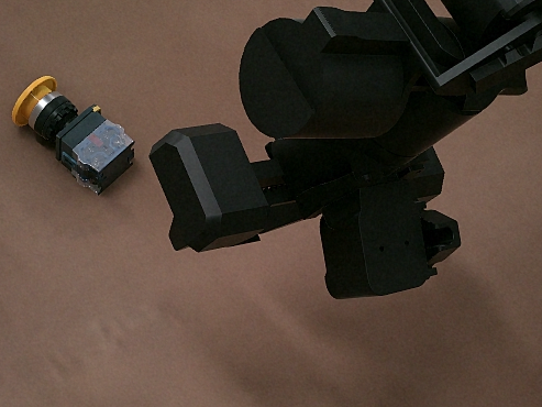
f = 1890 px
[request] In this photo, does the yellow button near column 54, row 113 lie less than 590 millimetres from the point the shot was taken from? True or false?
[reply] false
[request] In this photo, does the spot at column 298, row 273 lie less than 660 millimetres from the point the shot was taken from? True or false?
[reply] false
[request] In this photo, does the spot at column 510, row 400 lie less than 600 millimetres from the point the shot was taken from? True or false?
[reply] false
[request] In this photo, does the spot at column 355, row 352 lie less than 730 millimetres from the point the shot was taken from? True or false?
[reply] false
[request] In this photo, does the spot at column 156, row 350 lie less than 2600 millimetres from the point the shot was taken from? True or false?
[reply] true
